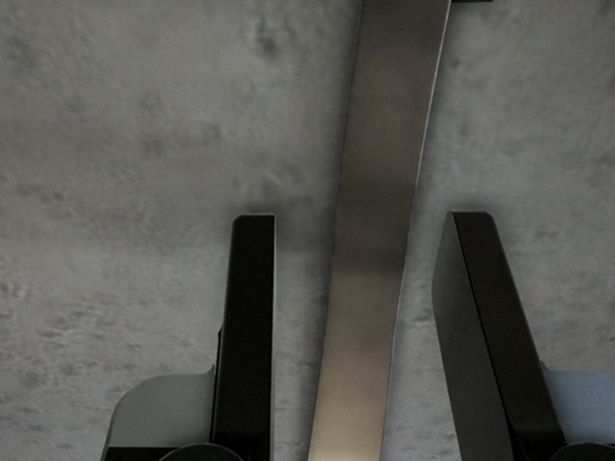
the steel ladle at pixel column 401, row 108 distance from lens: 8.9 cm
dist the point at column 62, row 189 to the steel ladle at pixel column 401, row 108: 5.5 cm
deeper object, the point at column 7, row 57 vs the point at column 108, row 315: the point at column 108, row 315
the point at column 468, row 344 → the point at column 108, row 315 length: 7.3 cm
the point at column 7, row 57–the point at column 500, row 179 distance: 7.4 cm
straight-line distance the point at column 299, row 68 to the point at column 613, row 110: 4.5 cm
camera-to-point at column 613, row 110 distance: 9.4 cm
